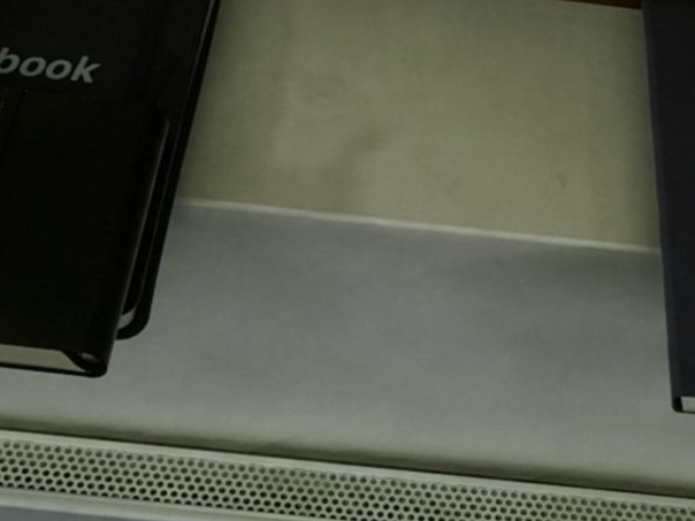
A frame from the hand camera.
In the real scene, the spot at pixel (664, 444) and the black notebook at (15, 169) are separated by 32.6 centimetres, point to point.
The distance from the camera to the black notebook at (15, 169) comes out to 42.8 centimetres.
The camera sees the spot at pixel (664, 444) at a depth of 57.4 centimetres.
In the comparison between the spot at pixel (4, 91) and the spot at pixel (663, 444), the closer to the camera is the spot at pixel (4, 91).
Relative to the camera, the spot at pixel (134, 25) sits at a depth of 50.1 centimetres.
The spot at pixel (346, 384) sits 56.2 centimetres from the camera.
